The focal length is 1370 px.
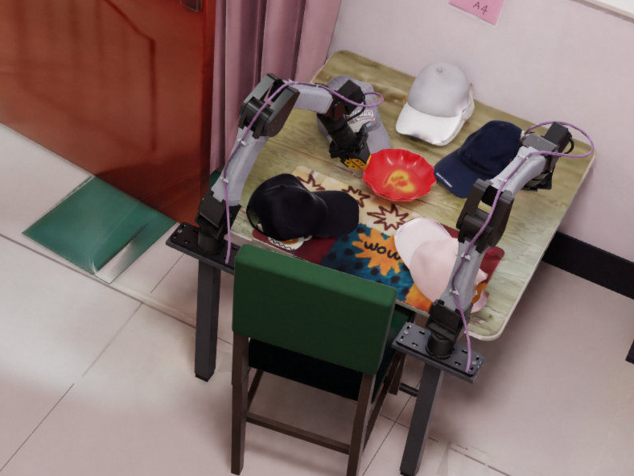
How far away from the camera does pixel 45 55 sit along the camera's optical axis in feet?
13.119

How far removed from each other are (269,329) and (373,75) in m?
1.117

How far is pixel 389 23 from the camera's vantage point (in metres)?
3.857

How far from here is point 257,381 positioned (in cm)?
350.9

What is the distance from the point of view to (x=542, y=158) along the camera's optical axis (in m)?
3.037

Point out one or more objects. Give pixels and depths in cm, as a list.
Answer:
- black baseball cap [307,213]: 340.3 cm
- green floor mat [92,237]: 404.7 cm
- light grey cap [442,84]: 372.5 cm
- red scalloped dish [405,169]: 360.6 cm

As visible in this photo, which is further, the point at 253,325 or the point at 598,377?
the point at 598,377

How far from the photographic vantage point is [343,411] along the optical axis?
3.697m

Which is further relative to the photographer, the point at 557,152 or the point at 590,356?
the point at 590,356

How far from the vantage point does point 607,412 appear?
12.379 feet

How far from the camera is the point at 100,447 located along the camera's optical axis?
3.549 m

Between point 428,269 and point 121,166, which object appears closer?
point 428,269

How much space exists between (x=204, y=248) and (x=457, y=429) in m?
0.889

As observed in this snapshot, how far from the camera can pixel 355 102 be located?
3371 mm

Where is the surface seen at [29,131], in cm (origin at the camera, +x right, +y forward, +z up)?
(-89.3, 428.1, 32.9)

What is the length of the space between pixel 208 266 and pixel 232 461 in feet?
1.683

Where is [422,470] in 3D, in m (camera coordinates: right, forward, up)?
(0.278, 3.586, -0.611)

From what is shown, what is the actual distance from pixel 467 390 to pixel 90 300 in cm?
108.9
